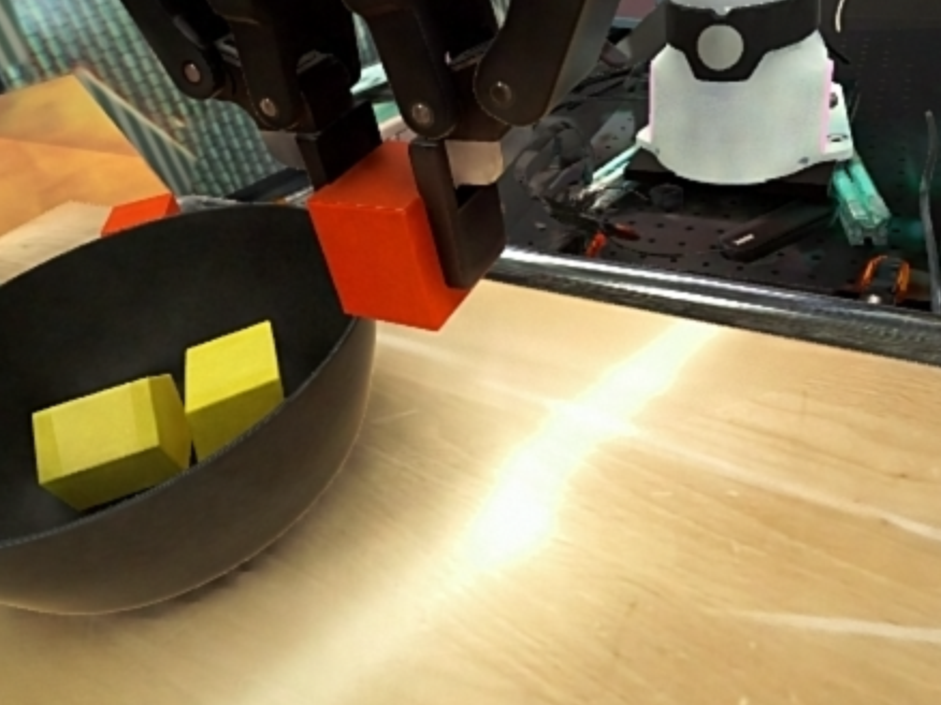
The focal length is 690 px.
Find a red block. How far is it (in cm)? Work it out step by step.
Pixel: (364, 252)
Opposite edges: (349, 170), (428, 330)
Size in the image = √((428 - 349)² + (330 - 170)²) = 178 px
Actual size ≈ 4.1 cm
Depth = focal length · actual size / size in the image = 690 · 4.1 / 178 = 15.9 cm
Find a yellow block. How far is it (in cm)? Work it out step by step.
Pixel: (78, 443)
Opposite edges: (94, 393), (128, 494)
Size in the image = √((128 - 94)² + (494 - 393)²) = 107 px
Actual size ≈ 4.0 cm
Depth = focal length · actual size / size in the image = 690 · 4.0 / 107 = 25.8 cm
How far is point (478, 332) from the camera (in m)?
0.305
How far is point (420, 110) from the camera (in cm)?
13.0
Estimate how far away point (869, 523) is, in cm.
19.9
